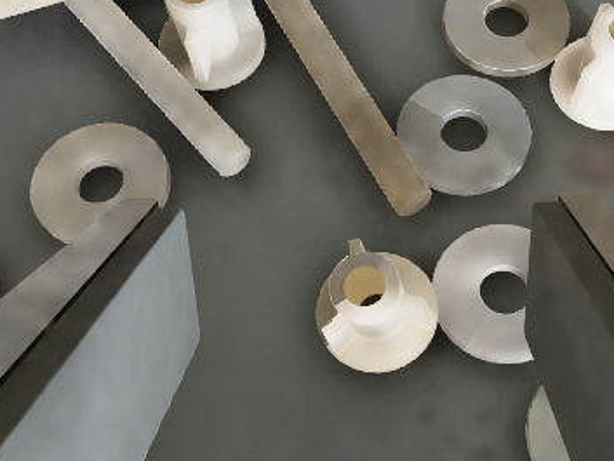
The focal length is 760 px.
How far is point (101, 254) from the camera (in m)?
0.07
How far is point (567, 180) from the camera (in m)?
0.16
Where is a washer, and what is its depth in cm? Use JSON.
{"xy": [110, 143], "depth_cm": 16.1}
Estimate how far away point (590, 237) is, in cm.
7.4
